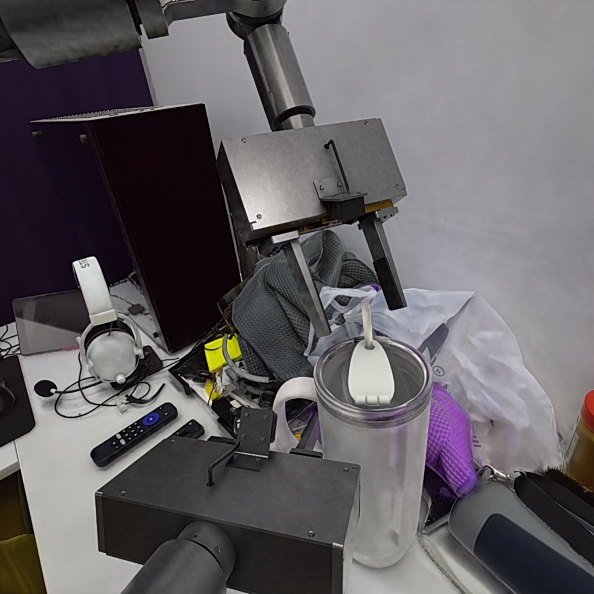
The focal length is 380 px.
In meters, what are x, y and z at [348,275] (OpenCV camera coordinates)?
(0.093, -0.039, 0.690)

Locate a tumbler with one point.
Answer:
[357,374]

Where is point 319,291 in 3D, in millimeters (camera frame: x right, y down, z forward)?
(36, -9, 608)

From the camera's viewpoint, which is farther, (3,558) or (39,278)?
(39,278)

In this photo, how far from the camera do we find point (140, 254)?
0.705m

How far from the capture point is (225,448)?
0.304 m

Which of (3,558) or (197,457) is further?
(3,558)

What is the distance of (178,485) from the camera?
25.6cm

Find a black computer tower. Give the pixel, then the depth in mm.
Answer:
(162, 170), 686 mm

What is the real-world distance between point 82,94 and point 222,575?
3.866 ft

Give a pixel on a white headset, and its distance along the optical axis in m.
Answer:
[102, 347], 0.667 m

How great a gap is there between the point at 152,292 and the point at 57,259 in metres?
0.531

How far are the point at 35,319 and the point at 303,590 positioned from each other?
89.5 centimetres

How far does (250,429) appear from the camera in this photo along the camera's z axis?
0.297m

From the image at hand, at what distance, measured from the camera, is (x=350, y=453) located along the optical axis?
0.322m

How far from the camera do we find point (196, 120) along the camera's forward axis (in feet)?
2.294

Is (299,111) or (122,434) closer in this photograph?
(299,111)

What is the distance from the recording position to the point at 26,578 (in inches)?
23.14

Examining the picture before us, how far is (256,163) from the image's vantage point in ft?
1.066

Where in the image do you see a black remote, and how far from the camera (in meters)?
[153,420], 0.632 meters

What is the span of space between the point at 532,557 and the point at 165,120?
77.1 cm
